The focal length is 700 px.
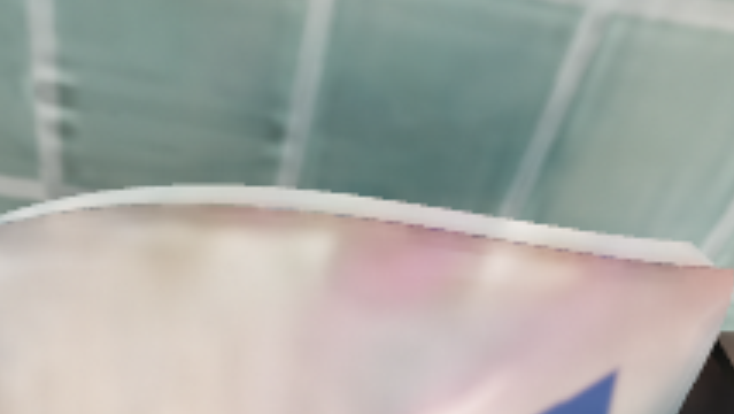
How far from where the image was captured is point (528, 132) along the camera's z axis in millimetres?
117

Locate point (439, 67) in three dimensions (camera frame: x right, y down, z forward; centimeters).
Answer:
(1.0, -2.0, 11.0)

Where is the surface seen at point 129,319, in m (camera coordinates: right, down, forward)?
(-0.023, 0.011, 0.064)

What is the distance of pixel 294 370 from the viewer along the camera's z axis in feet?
0.208

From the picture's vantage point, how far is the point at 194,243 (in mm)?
65

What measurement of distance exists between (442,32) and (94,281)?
6.4 cm

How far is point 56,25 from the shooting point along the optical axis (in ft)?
0.333

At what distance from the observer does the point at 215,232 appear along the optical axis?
0.064m

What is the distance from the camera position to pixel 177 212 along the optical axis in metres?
0.063

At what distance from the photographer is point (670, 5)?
107 mm

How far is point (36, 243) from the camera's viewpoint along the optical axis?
0.064 m

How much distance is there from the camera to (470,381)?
0.066 meters

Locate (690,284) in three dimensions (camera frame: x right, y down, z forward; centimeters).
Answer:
(3.2, 0.8, 7.1)
